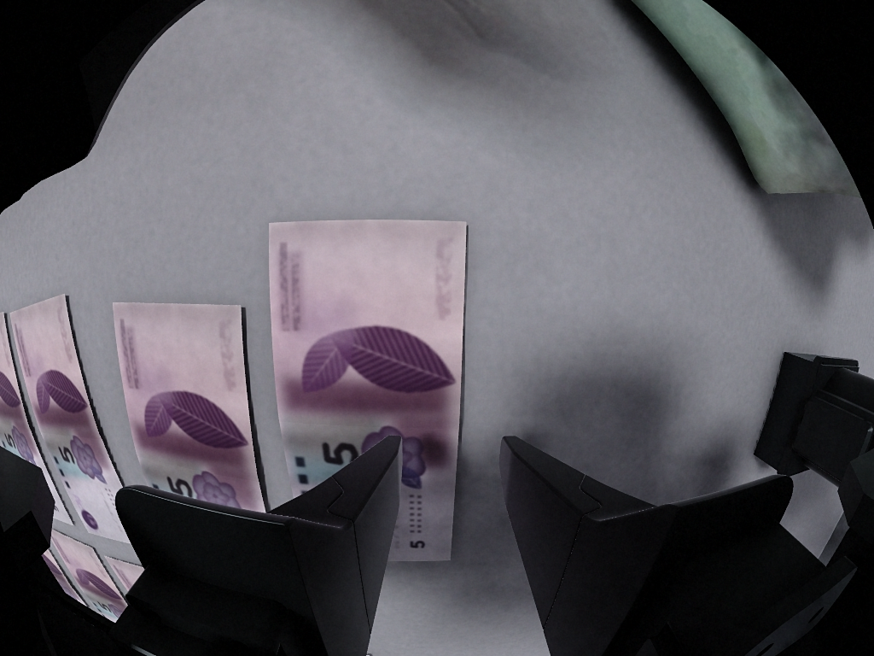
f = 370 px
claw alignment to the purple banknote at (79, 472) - 19.4 cm to the left, 4.1 cm down
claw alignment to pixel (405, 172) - 1.4 cm to the left, 8.4 cm up
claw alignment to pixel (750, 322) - 14.1 cm to the right, 3.5 cm up
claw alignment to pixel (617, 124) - 6.1 cm to the right, 10.8 cm up
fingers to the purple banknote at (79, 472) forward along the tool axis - 0.9 cm
